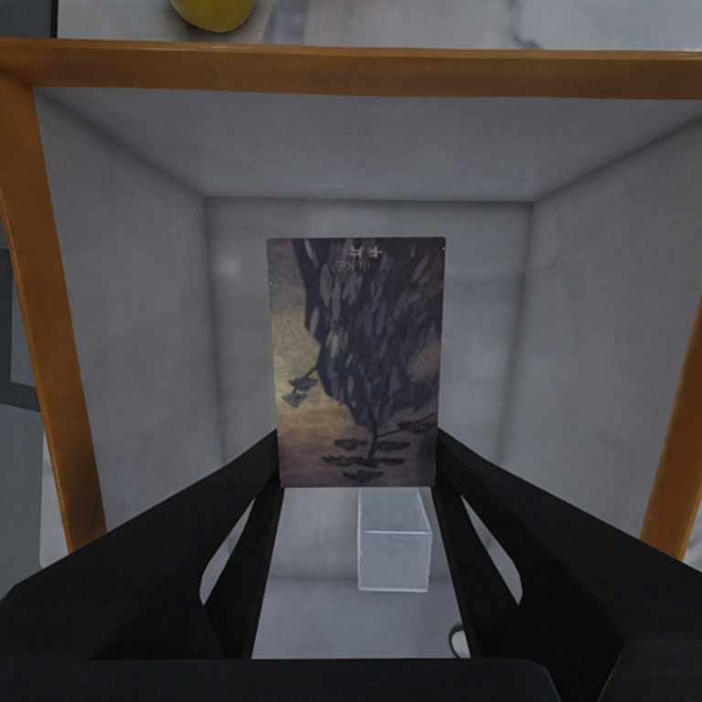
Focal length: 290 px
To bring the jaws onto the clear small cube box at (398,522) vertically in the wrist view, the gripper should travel 9.3 centimeters down.
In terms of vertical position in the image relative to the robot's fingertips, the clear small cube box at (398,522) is further down.
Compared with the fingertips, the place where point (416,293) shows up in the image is higher.
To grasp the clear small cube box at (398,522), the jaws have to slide right.
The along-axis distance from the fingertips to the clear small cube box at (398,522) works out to 3.1 centimeters.
